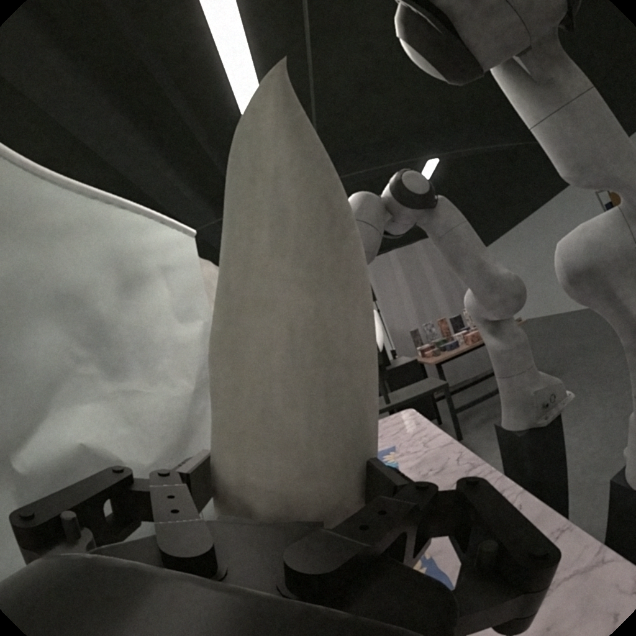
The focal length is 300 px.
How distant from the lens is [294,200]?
0.112 metres

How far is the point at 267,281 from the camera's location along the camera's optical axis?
0.355 ft

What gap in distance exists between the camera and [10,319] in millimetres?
408

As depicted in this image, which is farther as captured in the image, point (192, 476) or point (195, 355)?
point (195, 355)

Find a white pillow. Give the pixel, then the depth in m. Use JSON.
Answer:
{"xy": [313, 328], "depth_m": 0.108}

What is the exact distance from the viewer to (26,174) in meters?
0.481

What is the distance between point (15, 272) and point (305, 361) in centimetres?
80.7

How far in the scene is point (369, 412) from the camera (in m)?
0.128

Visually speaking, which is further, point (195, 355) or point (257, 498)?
point (195, 355)

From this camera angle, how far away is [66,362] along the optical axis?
1.813 feet

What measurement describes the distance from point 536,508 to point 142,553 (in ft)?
1.713

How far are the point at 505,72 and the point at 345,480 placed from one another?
39.8cm

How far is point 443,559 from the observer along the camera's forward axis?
0.306m

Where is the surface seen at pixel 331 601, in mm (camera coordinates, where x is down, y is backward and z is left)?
(53, -37, -3)

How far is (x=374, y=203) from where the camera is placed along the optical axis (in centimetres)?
62.3

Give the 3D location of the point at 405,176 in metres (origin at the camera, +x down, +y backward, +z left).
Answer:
(-0.310, -0.583, -0.193)

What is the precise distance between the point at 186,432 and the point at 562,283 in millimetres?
1025

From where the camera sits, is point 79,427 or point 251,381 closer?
point 251,381
